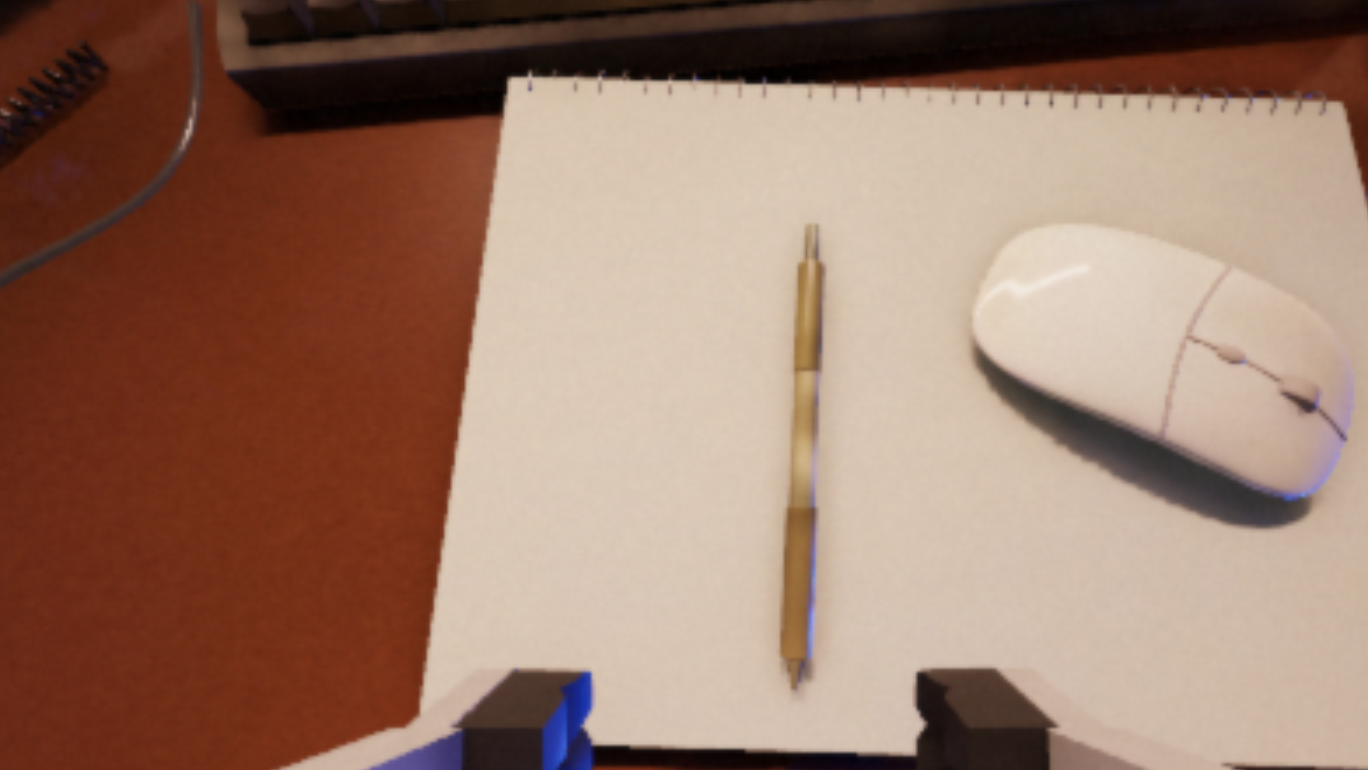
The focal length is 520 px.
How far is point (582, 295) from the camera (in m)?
0.174
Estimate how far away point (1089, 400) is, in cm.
14.9
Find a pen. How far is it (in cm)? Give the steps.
Position in the image: (795, 575)
Edges: (794, 688), (812, 224)
Span in the image = sqrt((812 - 794)**2 + (688 - 224)**2) = 464 px
Actual span ~ 14.0 cm
Depth = focal length * actual span / span in the image = 520 * 14.0 / 464 = 15.7 cm
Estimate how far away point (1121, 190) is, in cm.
18.0
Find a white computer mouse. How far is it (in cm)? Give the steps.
Position in the image: (1079, 344)
Edges: (1133, 430), (1209, 259)
Span in the image = sqrt((1209 - 1133)**2 + (430 - 259)**2) = 187 px
Actual span ~ 5.7 cm
Depth = focal length * actual span / span in the image = 520 * 5.7 / 187 = 15.9 cm
